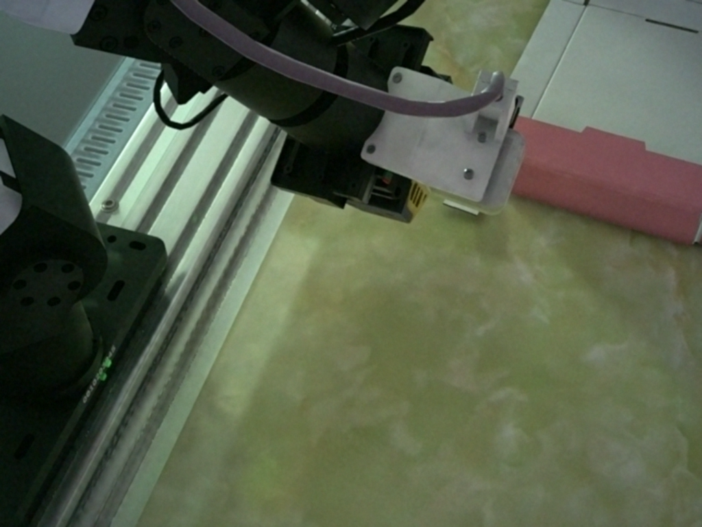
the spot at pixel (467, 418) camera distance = 64.2cm
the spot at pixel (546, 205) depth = 73.7cm
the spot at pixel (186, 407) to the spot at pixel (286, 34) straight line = 25.6cm
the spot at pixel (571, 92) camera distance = 79.7cm
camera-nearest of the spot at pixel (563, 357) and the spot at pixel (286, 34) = The spot at pixel (286, 34)
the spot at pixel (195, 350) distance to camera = 71.3cm
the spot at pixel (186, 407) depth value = 67.7cm
